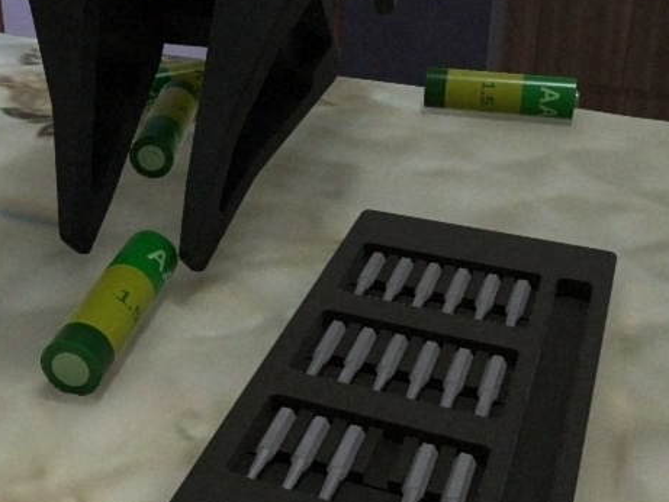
Q1. Could you tell me how far apart pixel (629, 395) and pixel (630, 322) really are, in mm? Format: JSON
A1. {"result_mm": 28}

Q2. how much further is pixel (486, 3) than pixel (629, 395) from the cam
Answer in mm. Format: JSON
A2. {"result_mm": 1414}

Q3. Compare the depth of pixel (250, 163) and pixel (341, 346); which is closer to the camera? Format: JSON
A3. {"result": "pixel (341, 346)"}

